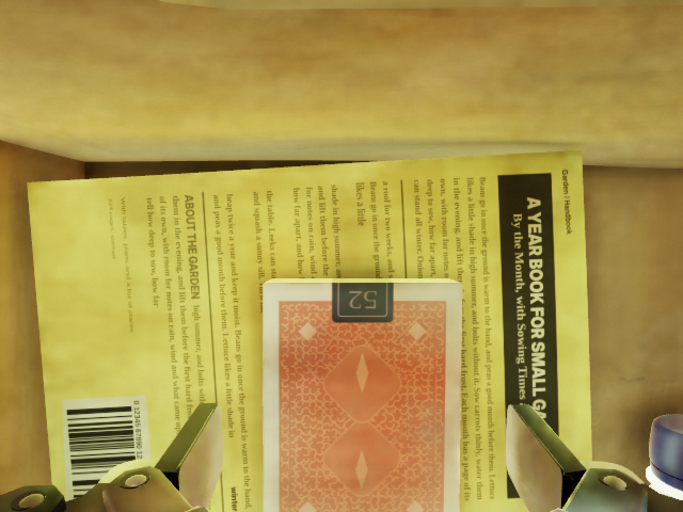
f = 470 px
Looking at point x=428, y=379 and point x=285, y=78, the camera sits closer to point x=285, y=78.
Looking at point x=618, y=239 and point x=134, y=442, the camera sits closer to point x=134, y=442.
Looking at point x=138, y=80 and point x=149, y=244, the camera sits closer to point x=138, y=80.
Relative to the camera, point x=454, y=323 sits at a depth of 15.3 centimeters.
